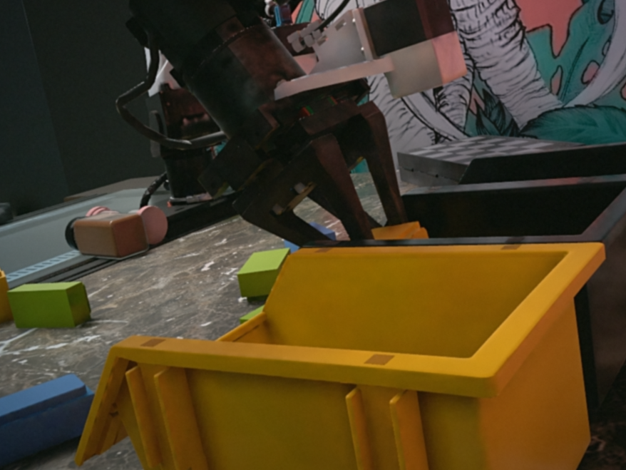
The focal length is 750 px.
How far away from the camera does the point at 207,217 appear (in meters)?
0.943

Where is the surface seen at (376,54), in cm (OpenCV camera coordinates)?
(3.0, -8.7, 36.1)

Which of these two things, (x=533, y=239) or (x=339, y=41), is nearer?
(x=533, y=239)

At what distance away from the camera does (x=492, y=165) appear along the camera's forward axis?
53.4cm

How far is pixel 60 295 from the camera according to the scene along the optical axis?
576 millimetres

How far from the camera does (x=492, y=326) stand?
30.0 centimetres

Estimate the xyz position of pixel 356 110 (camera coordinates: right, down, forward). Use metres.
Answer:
(0.024, -0.068, 0.411)

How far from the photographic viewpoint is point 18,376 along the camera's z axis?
49.1 cm

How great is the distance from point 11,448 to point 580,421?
0.867ft

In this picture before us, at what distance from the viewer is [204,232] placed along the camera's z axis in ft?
2.884

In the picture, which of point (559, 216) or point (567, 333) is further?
point (559, 216)

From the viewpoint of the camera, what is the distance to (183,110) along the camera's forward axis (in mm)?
897

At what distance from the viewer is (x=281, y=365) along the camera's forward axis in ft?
0.721

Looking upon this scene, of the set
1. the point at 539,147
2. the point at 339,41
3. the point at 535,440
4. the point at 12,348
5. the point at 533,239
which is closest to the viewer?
the point at 535,440

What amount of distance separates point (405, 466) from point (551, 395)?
0.075 meters

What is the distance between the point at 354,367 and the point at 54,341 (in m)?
0.407

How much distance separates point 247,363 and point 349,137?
219 mm
